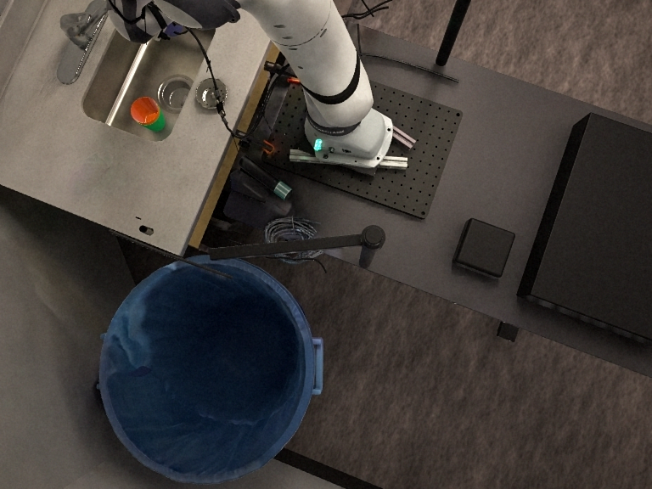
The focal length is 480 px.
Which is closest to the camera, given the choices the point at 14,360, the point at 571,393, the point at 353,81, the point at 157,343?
the point at 353,81

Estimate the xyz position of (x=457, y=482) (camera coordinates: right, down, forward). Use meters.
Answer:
(0.536, 0.973, 1.973)

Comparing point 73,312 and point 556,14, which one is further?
point 556,14

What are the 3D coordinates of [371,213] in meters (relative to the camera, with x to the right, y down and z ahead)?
(0.118, -0.081, 1.256)

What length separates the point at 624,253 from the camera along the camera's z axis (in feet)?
3.736

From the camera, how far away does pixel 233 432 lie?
57.28 inches

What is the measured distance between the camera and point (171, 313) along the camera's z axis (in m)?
1.485

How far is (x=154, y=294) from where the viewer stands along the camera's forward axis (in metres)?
1.305

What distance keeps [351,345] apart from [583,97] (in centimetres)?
151.3

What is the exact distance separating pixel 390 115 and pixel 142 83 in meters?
0.776

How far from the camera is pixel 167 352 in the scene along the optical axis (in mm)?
1545

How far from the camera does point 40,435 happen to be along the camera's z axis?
1156 mm

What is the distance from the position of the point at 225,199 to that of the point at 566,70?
1.643 meters

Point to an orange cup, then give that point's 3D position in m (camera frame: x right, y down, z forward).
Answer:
(144, 105), at (-0.524, -0.401, 1.395)

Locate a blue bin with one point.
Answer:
[210, 337]

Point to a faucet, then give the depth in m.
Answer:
[73, 64], 1.300 m

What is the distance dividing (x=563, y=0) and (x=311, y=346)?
2.045m

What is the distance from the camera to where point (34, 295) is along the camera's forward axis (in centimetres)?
137.5

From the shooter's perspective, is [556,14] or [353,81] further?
[556,14]

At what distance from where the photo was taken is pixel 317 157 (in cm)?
121.6
